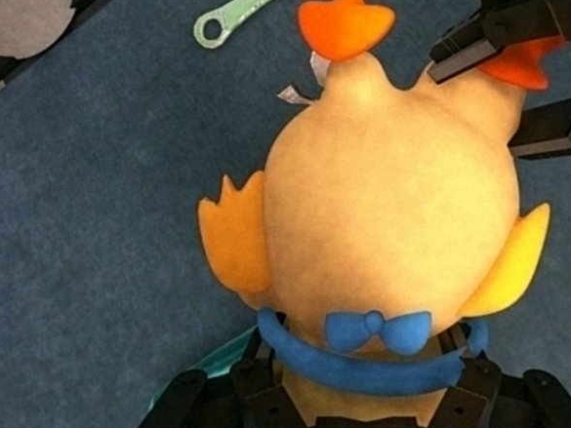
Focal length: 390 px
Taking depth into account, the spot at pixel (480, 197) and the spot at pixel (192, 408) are 4.6 inches apart.
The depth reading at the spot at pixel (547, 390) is 5.0 inches.
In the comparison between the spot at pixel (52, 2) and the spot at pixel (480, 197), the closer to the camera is the spot at pixel (480, 197).
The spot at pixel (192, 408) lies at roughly 5.7 inches from the camera.
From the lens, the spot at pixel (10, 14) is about 13.7 inches away.
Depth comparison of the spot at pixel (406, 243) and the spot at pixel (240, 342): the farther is the spot at pixel (240, 342).
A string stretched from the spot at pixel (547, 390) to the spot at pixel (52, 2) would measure 17.3 inches.
